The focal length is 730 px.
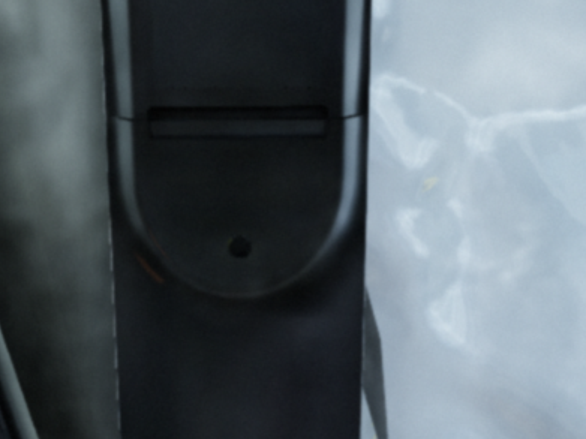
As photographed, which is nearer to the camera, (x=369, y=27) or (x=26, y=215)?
(x=369, y=27)

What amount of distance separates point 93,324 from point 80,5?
0.07 metres

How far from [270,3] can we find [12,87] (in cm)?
6.3

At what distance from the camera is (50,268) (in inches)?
6.35

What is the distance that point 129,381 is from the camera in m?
0.14

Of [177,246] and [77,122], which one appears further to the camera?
[77,122]

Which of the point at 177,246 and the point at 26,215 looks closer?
the point at 177,246

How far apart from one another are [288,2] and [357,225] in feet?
0.14

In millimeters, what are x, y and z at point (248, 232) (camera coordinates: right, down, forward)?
(-8, 2, 129)

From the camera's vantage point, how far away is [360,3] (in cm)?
13.0

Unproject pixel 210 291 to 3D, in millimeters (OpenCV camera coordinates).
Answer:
(-15, 13, 133)

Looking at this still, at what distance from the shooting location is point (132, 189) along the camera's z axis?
0.416 ft

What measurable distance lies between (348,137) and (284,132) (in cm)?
1.2

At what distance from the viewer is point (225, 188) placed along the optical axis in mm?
126

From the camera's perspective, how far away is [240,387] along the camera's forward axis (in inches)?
5.63

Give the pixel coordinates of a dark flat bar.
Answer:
[189, 276]

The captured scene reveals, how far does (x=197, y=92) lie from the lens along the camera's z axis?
0.12m

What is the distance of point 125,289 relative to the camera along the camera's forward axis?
13.8 cm
